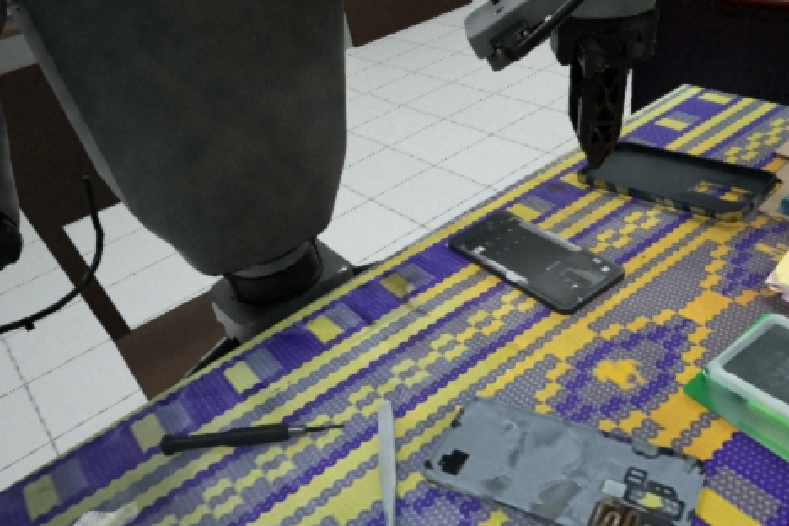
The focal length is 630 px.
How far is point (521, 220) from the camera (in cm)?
59.7
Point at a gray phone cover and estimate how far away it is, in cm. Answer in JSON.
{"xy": [489, 461], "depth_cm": 40.1}
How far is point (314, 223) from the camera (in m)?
0.564
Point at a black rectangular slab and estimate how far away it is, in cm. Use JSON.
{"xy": [575, 280], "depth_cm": 51.4}
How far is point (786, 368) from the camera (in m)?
0.408
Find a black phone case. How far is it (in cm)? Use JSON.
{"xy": [648, 172], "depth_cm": 63.6}
